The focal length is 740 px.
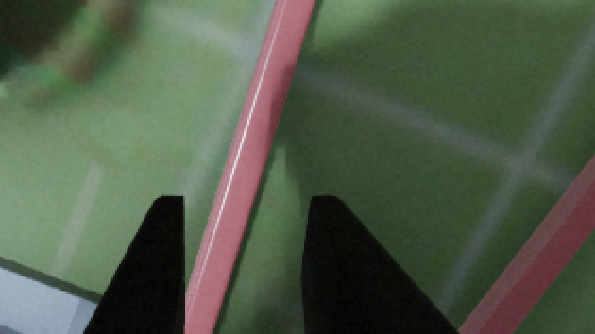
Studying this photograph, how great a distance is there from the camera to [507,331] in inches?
5.46

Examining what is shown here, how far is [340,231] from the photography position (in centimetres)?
7.6

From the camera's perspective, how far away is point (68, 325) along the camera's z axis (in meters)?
0.132

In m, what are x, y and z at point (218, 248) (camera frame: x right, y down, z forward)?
(-0.014, 0.014, 0.127)

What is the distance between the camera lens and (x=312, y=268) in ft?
0.278

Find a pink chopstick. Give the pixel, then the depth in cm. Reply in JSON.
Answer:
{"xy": [276, 63], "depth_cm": 11.9}

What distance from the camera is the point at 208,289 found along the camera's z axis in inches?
5.09

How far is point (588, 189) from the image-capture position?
13.2 centimetres

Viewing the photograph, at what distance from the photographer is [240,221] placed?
0.126m

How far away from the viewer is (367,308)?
0.063 metres

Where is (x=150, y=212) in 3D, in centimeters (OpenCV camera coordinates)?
(-1.6, 0.5, 7.8)
